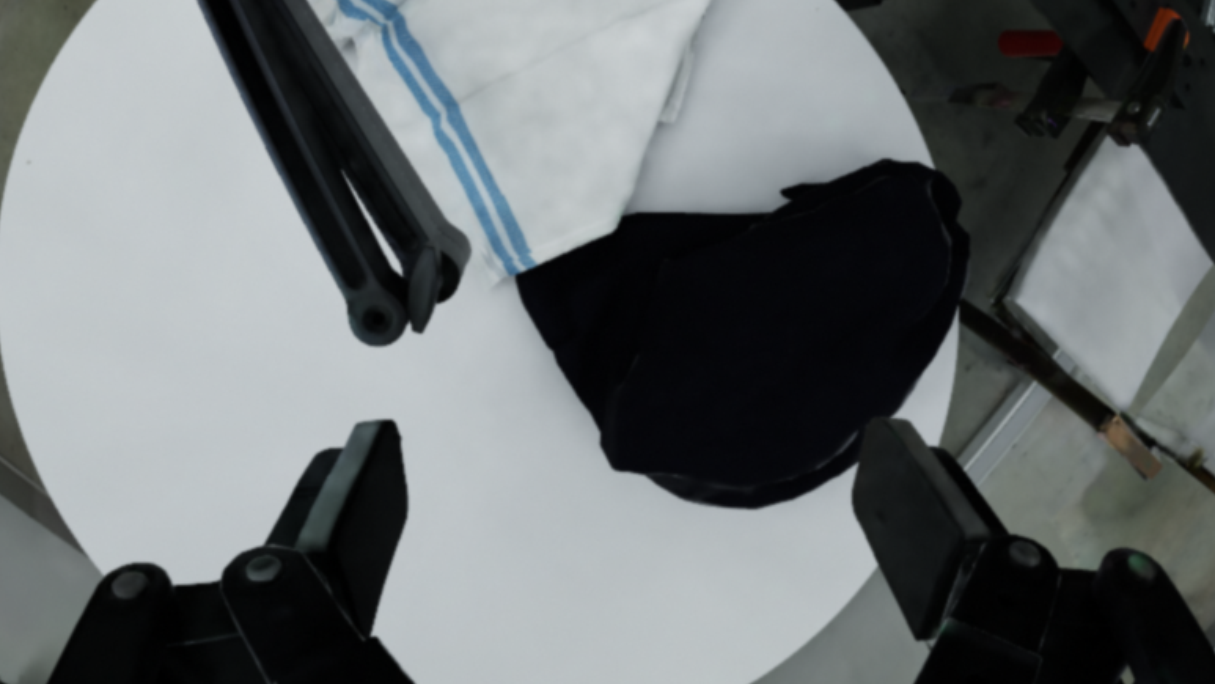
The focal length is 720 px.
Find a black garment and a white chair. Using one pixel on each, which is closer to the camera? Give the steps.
Black garment: at (748, 408), depth ≈ 48.8 cm
White chair: at (1137, 250), depth ≈ 87.0 cm
Comparison: 48.8 < 87.0
Closer: black garment
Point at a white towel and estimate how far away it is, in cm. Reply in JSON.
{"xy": [536, 43], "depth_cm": 44.2}
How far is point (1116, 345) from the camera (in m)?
0.922
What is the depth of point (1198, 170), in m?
0.386
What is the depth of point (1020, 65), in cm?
114.7
